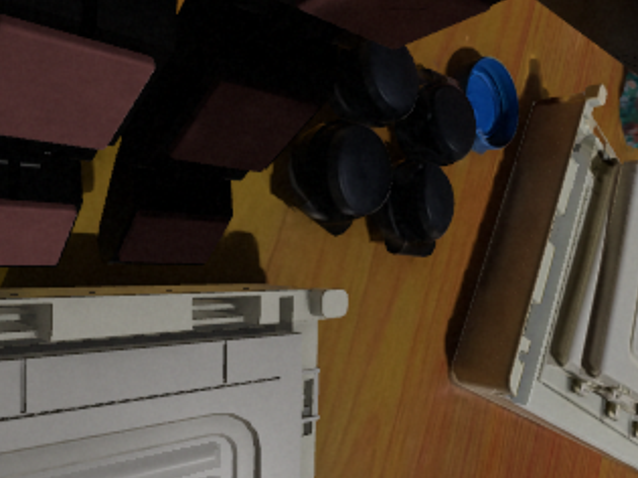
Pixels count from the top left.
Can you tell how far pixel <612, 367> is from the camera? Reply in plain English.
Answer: Pixel <612, 367> sits 0.322 m from the camera.
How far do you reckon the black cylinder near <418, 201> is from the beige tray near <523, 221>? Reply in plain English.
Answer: Going straight from the black cylinder near <418, 201> to the beige tray near <523, 221> covers 0.111 m.
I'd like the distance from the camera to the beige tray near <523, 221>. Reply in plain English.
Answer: The range from the camera to the beige tray near <523, 221> is 0.345 m.
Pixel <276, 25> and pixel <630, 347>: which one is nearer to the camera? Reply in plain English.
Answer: Between pixel <276, 25> and pixel <630, 347>, the lens is nearest to pixel <276, 25>.
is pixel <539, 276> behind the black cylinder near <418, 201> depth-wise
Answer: Yes
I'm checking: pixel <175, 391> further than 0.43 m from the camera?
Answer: No
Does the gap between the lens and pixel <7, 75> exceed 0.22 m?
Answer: No
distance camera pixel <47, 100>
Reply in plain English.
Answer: The estimated depth of pixel <47, 100> from the camera is 0.121 m.
